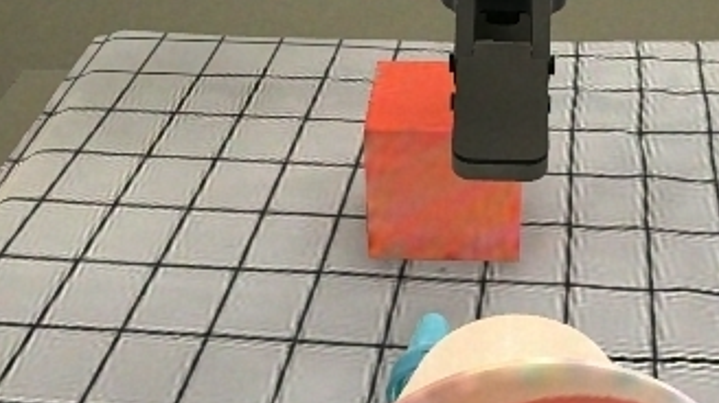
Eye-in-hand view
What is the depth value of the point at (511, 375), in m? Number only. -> 0.108
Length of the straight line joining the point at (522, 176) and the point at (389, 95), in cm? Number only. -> 27.7
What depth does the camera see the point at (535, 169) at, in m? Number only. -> 0.251
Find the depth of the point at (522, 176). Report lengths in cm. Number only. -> 25.2
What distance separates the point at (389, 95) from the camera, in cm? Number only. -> 52.5
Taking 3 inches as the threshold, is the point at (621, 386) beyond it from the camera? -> yes
